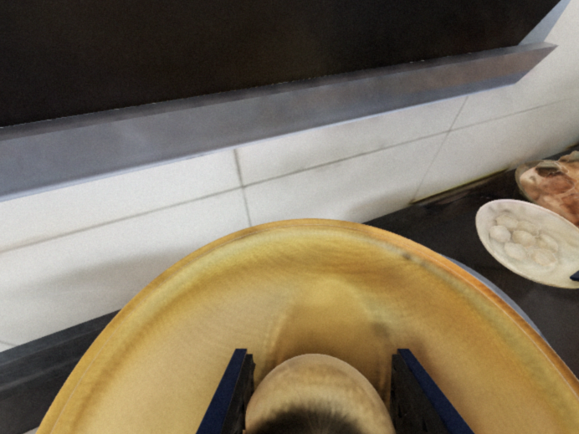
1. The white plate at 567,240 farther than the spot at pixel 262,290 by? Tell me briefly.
Estimated 10.7 inches.
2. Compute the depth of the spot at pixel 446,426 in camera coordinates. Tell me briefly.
I'd say 1.9 inches.
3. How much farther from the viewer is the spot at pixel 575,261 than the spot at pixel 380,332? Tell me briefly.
The spot at pixel 575,261 is 10.6 inches farther back.
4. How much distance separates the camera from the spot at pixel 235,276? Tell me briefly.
Close to 4.9 inches.
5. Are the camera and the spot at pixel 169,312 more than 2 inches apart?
Yes.
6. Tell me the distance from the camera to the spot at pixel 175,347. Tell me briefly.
Estimated at 3.9 inches.
